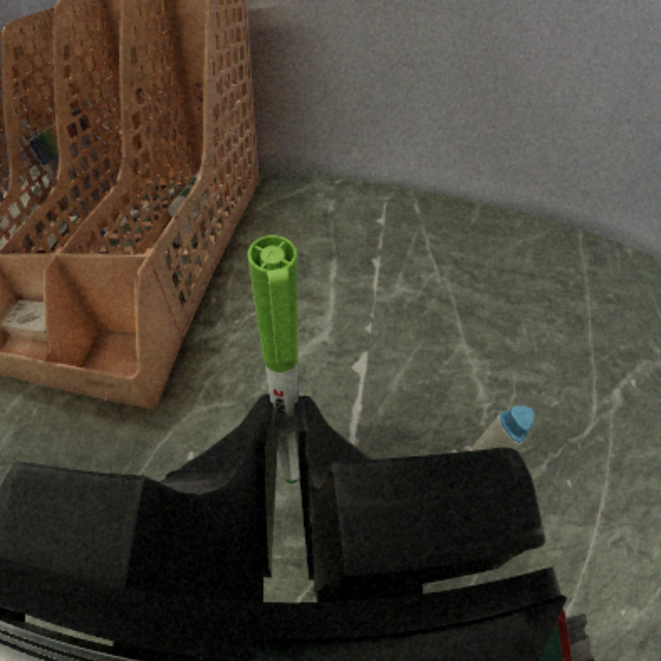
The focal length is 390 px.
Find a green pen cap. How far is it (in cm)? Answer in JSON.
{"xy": [279, 309], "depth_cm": 9.3}
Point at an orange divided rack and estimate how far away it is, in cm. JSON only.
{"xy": [119, 296], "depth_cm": 26.1}
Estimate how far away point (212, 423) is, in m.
0.25
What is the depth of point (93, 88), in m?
0.30
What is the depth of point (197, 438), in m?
0.25
